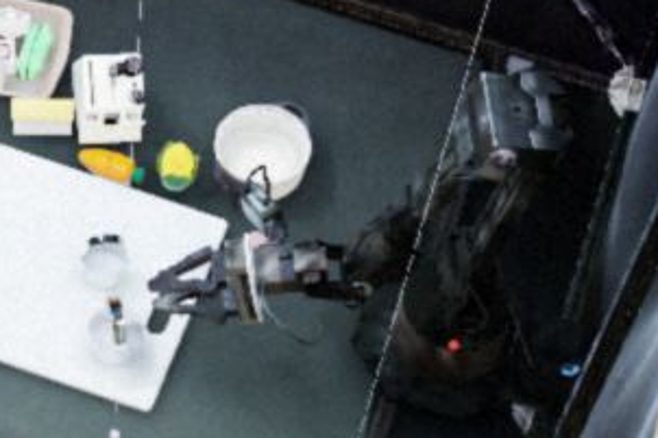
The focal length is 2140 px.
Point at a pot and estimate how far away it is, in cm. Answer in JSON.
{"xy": [256, 127], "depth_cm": 262.0}
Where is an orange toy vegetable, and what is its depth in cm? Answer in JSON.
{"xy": [92, 162], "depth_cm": 255.6}
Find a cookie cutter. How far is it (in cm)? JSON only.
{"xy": [110, 310], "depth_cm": 243.5}
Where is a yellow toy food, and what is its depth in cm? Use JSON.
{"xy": [184, 171], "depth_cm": 253.0}
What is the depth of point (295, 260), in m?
2.31
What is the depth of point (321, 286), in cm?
230.5
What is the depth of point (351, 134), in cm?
264.4
